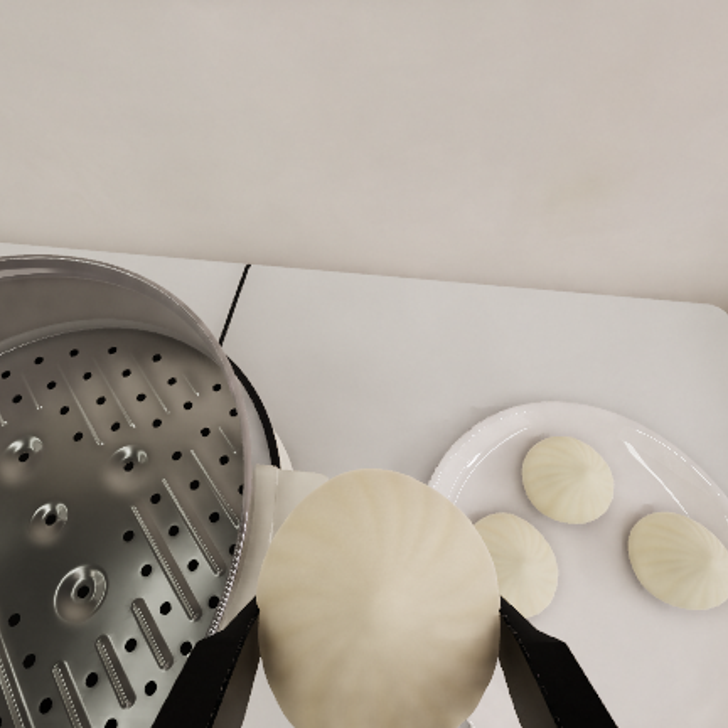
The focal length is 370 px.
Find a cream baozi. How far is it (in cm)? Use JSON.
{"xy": [383, 587], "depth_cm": 9.7}
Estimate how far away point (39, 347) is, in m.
0.294
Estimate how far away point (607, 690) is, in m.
0.312
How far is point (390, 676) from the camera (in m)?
0.094
